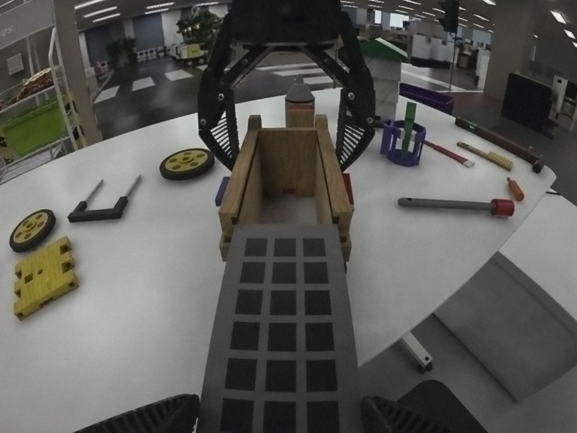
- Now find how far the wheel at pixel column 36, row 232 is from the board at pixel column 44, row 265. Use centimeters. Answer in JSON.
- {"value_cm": 7.8}
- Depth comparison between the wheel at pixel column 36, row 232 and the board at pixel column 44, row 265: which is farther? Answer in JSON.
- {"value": "wheel"}
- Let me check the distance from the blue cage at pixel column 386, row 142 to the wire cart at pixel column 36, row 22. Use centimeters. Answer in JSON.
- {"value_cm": 176.2}
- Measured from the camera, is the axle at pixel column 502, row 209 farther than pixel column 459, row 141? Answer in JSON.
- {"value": false}
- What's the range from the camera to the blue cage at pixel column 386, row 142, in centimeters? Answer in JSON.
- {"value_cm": 37.0}
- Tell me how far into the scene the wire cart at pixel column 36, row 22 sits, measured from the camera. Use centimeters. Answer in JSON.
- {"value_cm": 78.8}
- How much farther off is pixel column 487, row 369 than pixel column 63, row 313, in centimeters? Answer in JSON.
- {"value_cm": 59.8}
